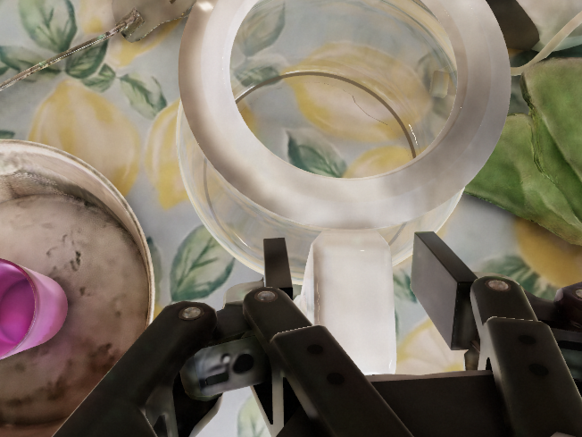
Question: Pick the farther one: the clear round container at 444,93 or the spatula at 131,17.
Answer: The spatula

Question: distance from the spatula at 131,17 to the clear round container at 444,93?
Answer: Around 19.8 cm

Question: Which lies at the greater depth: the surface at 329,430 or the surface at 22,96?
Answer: The surface at 22,96

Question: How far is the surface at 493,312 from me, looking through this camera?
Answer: Around 11.6 cm

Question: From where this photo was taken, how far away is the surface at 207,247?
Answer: Around 29.5 cm

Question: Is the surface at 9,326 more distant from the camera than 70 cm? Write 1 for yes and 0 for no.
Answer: 0

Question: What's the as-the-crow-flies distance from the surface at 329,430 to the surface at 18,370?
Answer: Around 25.8 cm

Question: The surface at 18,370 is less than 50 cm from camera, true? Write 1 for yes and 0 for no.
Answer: 1

